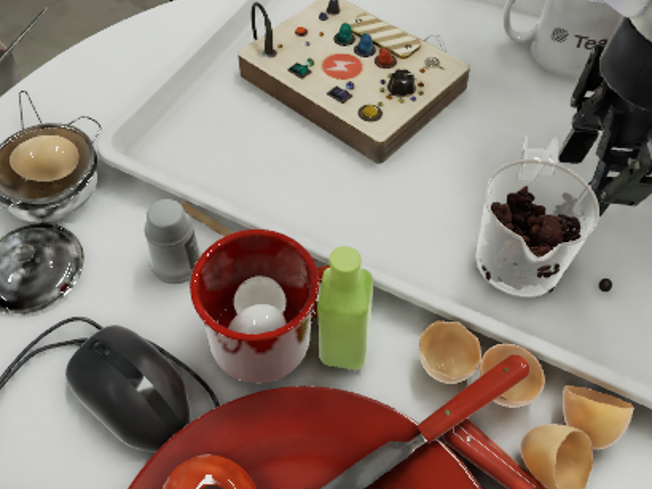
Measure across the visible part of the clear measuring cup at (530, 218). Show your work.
Real size ≈ 10.4 cm
Opposite edges: (491, 275), (567, 167)
Size in pixels = √((567 - 491)² + (275 - 167)²) = 132 px
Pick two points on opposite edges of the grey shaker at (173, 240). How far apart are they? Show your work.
Real size ≈ 3.8 cm
Opposite edges: (148, 245), (195, 237)
Size in pixels = √((195 - 148)² + (245 - 237)²) = 48 px
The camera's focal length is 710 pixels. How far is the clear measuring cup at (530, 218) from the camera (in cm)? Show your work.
Depth = focal length · real size / size in pixels = 710 · 10.4 / 132 = 55.9 cm
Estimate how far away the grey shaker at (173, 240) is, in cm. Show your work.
Depth = focal length · real size / size in pixels = 710 · 3.8 / 48 = 56.2 cm
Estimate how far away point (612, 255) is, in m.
0.597
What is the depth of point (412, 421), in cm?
48.6
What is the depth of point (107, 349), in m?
0.521
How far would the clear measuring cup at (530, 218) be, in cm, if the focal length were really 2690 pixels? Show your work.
Depth = focal length · real size / size in pixels = 2690 · 10.4 / 132 = 211.9 cm
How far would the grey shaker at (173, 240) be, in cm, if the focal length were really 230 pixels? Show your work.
Depth = focal length · real size / size in pixels = 230 · 3.8 / 48 = 18.2 cm
